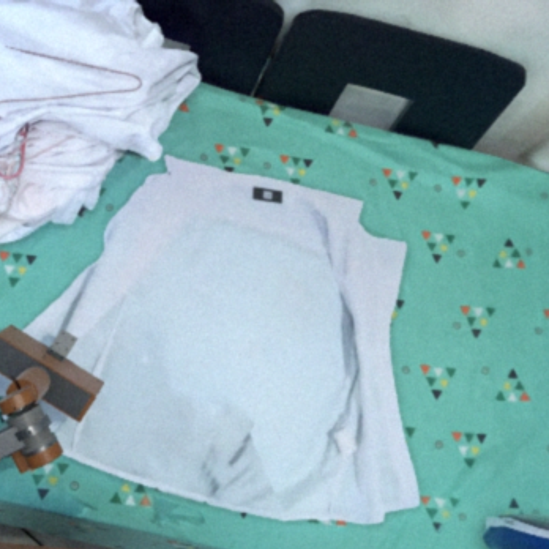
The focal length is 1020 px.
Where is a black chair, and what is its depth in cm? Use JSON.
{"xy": [442, 84], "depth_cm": 173.2}
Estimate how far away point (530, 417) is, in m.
1.705
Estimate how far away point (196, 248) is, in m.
1.695
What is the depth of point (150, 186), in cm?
171.4
